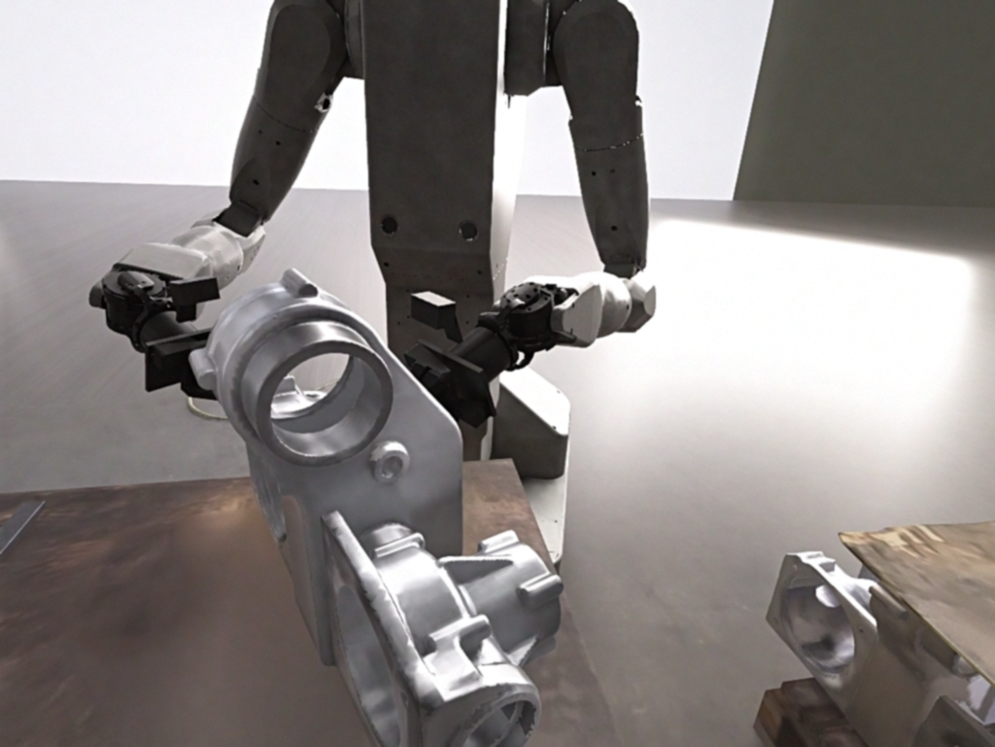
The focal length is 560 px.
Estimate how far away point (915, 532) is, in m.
0.787
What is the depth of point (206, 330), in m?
0.663
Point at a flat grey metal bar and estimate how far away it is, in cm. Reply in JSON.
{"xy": [13, 531], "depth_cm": 62.9}
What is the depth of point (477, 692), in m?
0.334
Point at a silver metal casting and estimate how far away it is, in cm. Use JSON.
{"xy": [387, 449], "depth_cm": 46.1}
